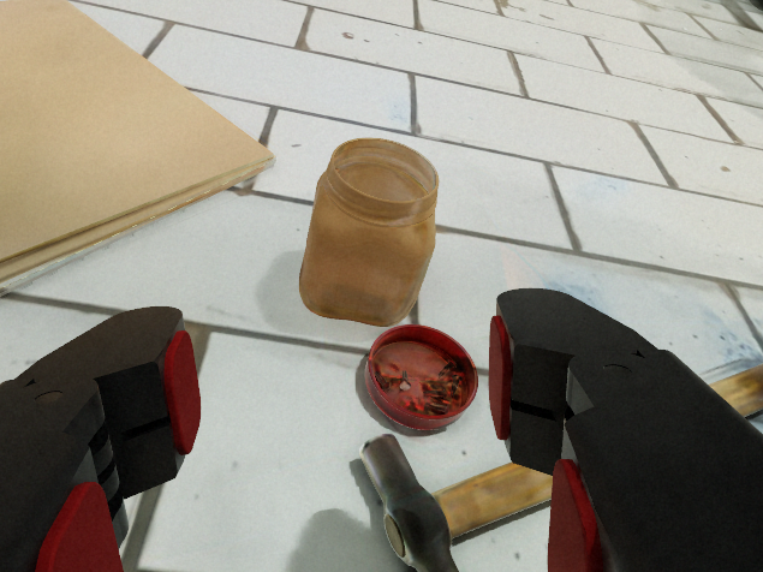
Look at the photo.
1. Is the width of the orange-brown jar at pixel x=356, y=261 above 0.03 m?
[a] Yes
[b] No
a
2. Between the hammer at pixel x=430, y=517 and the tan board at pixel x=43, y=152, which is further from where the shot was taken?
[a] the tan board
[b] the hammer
a
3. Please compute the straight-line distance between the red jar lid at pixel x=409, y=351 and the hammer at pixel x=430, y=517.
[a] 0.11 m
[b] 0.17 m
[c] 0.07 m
a
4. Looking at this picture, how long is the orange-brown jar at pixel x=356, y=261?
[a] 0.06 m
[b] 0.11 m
b
